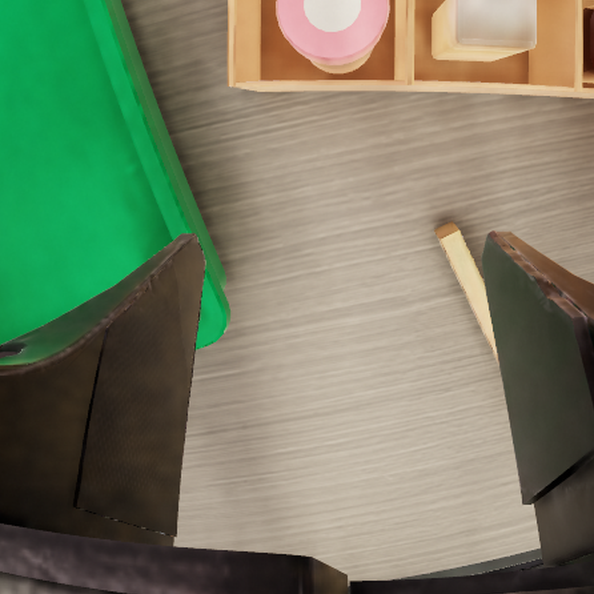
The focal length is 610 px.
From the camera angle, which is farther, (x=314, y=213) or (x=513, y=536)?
(x=513, y=536)

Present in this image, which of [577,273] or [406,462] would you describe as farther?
[406,462]

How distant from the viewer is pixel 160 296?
12.4cm

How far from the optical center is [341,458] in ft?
1.363

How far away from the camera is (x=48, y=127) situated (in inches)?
14.19

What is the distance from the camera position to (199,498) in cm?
43.6

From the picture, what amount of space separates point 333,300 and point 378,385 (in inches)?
2.59

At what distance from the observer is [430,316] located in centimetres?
37.8

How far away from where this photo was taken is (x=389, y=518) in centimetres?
42.9

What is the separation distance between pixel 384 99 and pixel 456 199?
7.4 cm

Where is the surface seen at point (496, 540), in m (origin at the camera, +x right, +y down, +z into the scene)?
(0.148, 0.192, 0.430)

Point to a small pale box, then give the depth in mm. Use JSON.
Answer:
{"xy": [500, 19], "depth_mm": 236}

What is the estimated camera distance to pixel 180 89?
1.145ft

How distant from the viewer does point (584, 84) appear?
318 mm

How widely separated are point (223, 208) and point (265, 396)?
12.7 cm

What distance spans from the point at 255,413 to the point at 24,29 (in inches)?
11.64

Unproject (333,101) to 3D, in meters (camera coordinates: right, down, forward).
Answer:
(0.020, -0.114, 0.343)
